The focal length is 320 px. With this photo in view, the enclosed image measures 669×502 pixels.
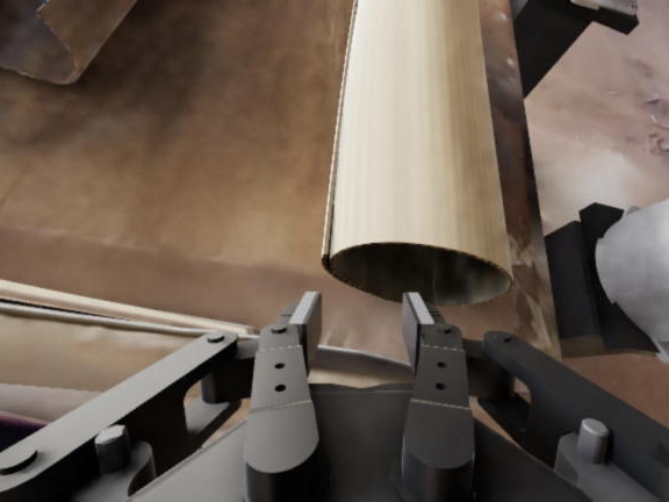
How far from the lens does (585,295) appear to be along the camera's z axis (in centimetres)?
33.3

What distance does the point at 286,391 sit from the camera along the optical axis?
7.3 centimetres

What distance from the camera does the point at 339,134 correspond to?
23.4 cm

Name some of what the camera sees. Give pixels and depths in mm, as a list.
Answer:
- long beige tube [424,202]: 175 mm

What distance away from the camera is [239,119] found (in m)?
0.339

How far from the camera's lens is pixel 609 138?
1.451 m

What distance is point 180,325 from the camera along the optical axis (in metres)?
0.222

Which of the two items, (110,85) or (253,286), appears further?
(110,85)

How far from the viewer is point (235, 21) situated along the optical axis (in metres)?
0.386

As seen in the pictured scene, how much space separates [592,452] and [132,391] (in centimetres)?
10.4

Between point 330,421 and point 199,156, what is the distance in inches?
11.84

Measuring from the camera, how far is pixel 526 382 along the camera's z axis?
8.3 cm

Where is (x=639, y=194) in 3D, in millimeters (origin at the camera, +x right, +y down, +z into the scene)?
(1427, -265, 1338)

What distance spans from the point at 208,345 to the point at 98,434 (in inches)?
1.38

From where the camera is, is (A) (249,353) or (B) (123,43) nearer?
(A) (249,353)

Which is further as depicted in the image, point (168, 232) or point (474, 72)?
point (168, 232)

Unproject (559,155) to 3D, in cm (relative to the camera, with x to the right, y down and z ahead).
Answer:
(101.4, -43.3, 133.5)

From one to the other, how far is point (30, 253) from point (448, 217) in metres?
0.297
